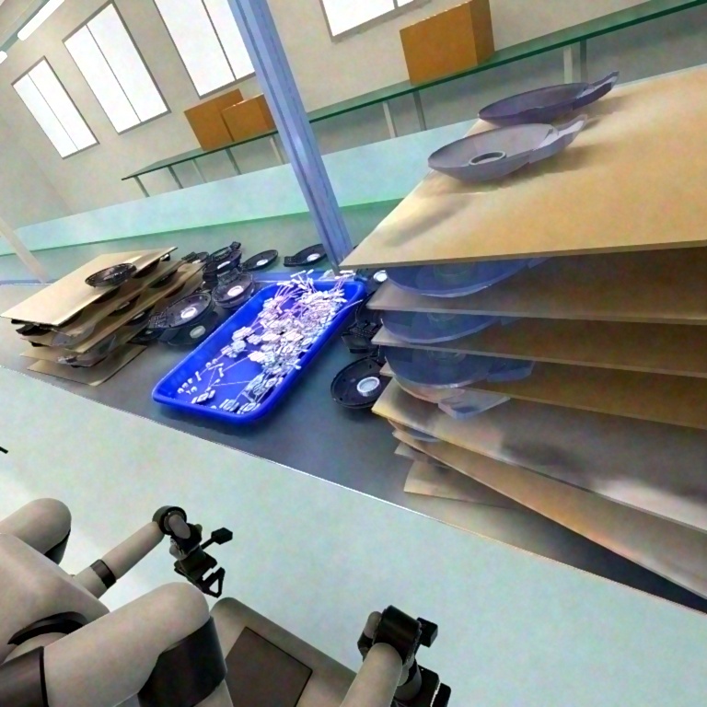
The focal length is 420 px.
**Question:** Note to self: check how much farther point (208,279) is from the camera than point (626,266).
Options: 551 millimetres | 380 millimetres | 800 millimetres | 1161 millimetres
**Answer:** 800 millimetres

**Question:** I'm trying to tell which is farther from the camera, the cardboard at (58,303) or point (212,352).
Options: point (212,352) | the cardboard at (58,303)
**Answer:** the cardboard at (58,303)

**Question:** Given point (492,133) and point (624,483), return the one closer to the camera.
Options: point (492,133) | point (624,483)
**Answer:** point (624,483)

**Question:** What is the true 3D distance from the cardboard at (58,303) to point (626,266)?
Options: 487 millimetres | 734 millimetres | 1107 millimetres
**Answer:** 1107 millimetres

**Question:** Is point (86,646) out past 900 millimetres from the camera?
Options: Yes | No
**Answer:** No

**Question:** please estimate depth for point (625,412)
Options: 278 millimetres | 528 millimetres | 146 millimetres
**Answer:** 278 millimetres

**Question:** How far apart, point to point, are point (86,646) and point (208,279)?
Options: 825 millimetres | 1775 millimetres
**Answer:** 825 millimetres

